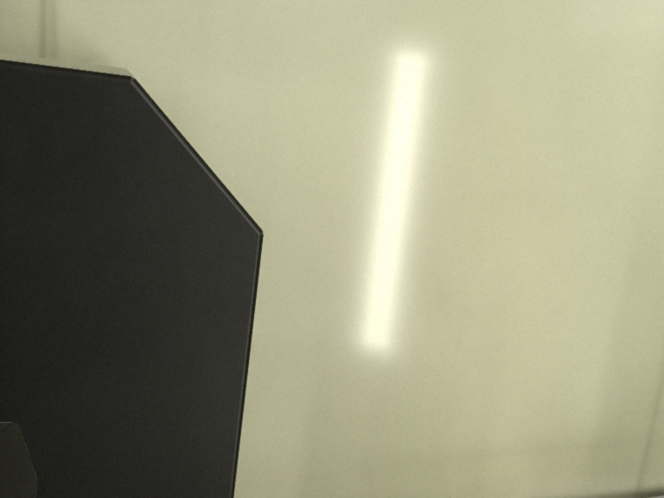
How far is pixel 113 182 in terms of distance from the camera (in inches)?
11.81

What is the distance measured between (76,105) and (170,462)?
17.0cm

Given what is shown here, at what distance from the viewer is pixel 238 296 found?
32.8 centimetres

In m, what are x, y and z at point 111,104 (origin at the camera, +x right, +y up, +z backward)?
(-0.090, 0.059, -0.292)

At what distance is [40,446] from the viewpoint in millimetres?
320

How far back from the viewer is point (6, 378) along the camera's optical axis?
1.010 feet

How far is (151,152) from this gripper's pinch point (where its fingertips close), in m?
0.219

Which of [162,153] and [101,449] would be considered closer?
[162,153]

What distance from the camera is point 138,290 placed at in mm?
314

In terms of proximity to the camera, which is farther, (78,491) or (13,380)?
(78,491)

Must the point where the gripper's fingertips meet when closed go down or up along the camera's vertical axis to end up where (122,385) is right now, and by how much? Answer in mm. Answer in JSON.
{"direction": "down", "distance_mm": 32}

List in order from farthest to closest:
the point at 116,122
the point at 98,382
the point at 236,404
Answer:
the point at 236,404
the point at 98,382
the point at 116,122

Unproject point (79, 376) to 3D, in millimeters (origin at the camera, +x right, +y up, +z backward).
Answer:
(-112, -57, -317)

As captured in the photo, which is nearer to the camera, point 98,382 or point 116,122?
point 116,122

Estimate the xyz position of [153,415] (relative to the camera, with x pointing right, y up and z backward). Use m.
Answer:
(-0.083, -0.077, -0.331)

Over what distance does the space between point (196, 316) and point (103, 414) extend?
6.2 centimetres

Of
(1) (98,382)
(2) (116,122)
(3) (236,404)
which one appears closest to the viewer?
(2) (116,122)

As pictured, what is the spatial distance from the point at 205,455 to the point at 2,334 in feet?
0.358

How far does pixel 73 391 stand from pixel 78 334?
1.07 inches

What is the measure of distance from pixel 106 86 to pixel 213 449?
0.573 ft

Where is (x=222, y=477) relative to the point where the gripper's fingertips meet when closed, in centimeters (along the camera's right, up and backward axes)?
(-5.7, -8.2, -24.0)

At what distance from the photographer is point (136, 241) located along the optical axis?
1.013ft

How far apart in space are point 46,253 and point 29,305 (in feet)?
0.078

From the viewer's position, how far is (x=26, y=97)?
28.2 centimetres

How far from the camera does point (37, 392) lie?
1.027 feet

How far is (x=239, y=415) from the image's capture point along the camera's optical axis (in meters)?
0.344
